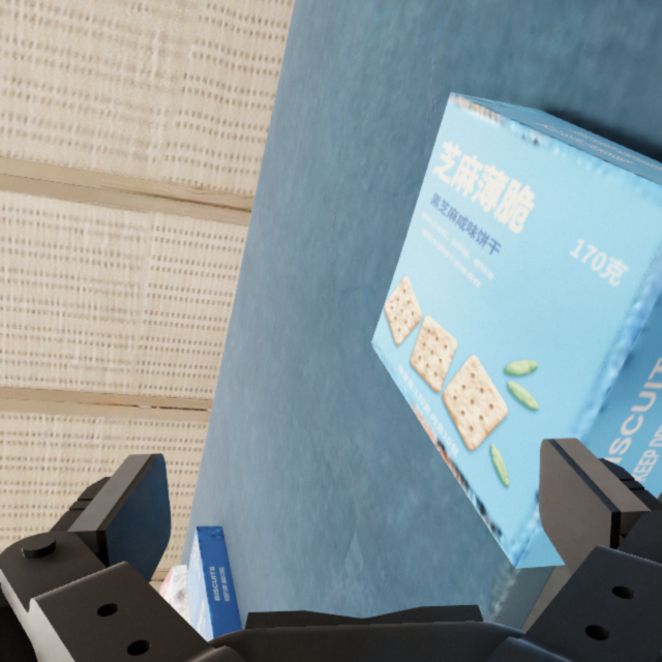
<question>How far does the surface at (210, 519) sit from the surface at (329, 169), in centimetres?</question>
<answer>The distance is about 60.1 centimeters.</answer>
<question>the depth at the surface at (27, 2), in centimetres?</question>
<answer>Roughly 105.6 centimeters.</answer>
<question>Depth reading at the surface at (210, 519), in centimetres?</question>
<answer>Its depth is about 96.7 centimeters.</answer>
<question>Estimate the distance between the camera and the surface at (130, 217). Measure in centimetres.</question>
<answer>About 122.1 centimeters from the camera.</answer>
